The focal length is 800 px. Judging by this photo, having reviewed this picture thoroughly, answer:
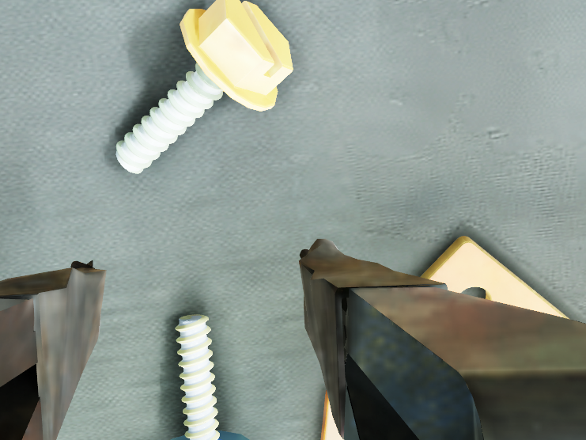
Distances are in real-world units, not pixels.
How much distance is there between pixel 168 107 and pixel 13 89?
1.86 inches

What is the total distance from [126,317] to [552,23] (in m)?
0.161

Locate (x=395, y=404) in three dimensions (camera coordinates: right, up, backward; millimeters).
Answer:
(11, -19, -84)

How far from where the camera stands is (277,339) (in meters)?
0.270

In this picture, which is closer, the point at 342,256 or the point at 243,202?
the point at 342,256

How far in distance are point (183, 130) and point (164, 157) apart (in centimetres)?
1.7

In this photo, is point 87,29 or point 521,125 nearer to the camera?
point 87,29

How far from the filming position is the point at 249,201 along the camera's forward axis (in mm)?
250

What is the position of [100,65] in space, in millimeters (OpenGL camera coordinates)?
(-56, 45, -229)

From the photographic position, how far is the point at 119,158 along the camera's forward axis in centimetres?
23.1

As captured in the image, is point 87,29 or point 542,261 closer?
point 87,29

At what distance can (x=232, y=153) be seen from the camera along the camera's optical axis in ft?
0.798

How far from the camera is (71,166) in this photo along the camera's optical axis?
0.784 feet

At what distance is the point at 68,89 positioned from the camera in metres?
0.230

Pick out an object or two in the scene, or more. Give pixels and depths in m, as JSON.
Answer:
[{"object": "yellow screw", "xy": [228, 35], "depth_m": 0.200}]

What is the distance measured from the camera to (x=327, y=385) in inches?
4.74

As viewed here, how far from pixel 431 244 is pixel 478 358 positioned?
199 mm

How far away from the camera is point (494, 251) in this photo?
266 mm
